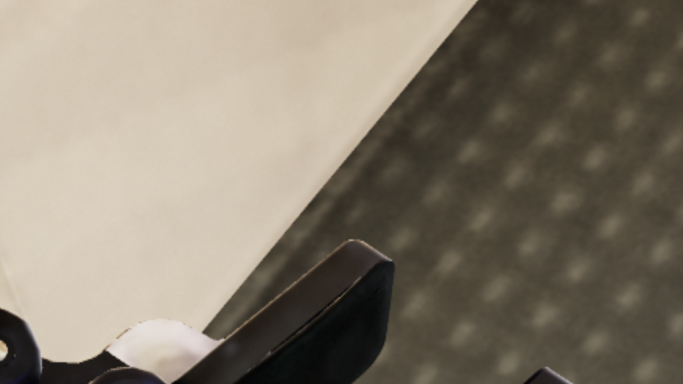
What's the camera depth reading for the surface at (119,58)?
70.8 centimeters
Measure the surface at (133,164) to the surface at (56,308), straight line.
5.8 centimeters
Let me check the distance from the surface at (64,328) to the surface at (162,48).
11.0 centimeters
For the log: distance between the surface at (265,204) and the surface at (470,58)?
19.1 centimeters
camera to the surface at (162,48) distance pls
73.0 centimeters
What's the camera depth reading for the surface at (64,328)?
76.4 centimeters
